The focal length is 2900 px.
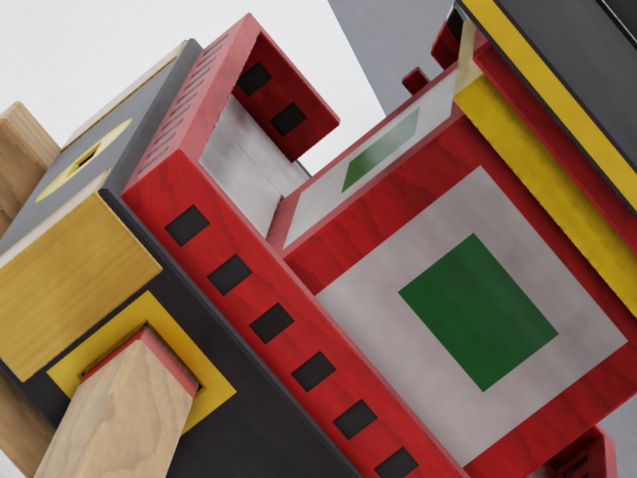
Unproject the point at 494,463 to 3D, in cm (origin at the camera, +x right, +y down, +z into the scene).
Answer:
(2.9, 3.7, 47.9)

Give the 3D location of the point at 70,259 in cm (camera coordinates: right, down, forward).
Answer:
(-3.8, 0.3, 44.3)

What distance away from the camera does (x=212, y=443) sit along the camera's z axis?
449 mm

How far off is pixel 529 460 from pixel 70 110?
0.31 metres

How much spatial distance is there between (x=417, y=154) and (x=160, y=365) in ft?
0.19

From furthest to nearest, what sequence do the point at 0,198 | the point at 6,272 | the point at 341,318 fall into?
the point at 0,198 → the point at 341,318 → the point at 6,272

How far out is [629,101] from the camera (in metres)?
0.43

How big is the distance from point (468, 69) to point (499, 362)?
0.158ft

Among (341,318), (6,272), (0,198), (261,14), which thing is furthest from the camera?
(261,14)

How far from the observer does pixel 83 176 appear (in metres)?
0.47

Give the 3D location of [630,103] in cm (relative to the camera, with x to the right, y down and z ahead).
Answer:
(4.7, -2.0, 43.6)

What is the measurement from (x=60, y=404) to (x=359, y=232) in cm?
5.8

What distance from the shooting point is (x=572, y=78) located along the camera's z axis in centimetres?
42.6

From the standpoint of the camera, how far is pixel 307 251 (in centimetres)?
47.2

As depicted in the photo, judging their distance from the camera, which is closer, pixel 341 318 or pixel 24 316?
pixel 24 316

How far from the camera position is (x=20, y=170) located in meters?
0.54

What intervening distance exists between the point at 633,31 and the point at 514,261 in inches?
1.78

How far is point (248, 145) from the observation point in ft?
1.74

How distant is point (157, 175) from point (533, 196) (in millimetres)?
64

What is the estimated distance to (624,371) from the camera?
18.65 inches

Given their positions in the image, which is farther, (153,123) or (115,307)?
(153,123)

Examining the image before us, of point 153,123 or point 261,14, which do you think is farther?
point 261,14

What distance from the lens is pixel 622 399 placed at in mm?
475
